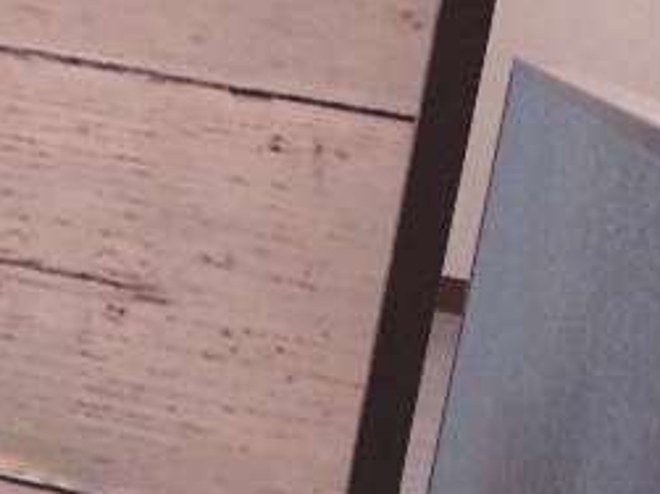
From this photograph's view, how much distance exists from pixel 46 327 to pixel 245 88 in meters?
0.076

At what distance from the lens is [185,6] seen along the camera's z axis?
0.345m

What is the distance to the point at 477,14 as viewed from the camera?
1.017 ft

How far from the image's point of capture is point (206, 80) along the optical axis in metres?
0.348

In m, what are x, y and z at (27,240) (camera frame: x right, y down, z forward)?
(-0.072, -0.001, 0.356)

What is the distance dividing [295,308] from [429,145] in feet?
0.199

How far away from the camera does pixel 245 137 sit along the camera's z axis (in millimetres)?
350

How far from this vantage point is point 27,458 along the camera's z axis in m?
0.365

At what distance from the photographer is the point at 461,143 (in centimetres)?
31.4

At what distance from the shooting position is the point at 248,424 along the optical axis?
0.360 m

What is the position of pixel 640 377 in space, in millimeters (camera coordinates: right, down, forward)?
(135, 57, 696)

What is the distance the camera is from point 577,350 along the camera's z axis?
34.96 inches

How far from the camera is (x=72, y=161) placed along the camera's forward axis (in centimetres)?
35.3

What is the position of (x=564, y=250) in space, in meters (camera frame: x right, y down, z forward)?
(0.151, 0.002, 1.021)
